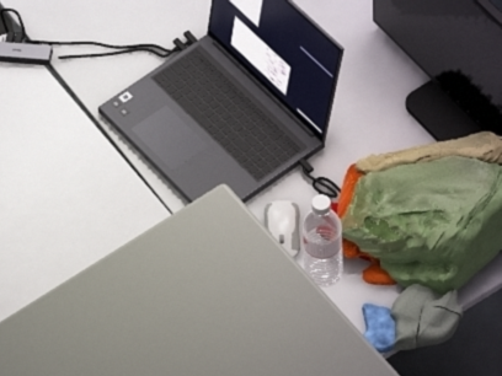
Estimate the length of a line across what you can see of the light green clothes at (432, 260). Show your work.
Physical size ≈ 30.4 cm
Edge pixels: (415, 163), (447, 340)
Size in pixels = √((447 - 415)² + (340 - 163)²) = 180 px
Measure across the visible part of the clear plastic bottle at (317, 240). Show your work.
Physical size ≈ 6.5 cm
Edge pixels: (302, 241), (342, 240)
Size in pixels = √((342 - 302)² + (241 - 240)²) = 40 px
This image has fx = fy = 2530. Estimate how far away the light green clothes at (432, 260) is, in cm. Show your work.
Distance = focal length · physical size / size in pixels = 2530 · 30.4 / 180 = 427.3 cm
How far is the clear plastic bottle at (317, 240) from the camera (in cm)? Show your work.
Distance = focal length · physical size / size in pixels = 2530 · 6.5 / 40 = 411.1 cm
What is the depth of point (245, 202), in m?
4.399
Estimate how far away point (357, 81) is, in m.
4.529
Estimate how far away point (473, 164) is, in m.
4.239
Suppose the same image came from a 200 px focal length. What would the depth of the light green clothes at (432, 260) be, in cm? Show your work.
Distance = focal length · physical size / size in pixels = 200 · 30.4 / 180 = 33.8 cm
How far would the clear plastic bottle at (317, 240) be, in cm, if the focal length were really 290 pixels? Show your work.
Distance = focal length · physical size / size in pixels = 290 · 6.5 / 40 = 47.1 cm
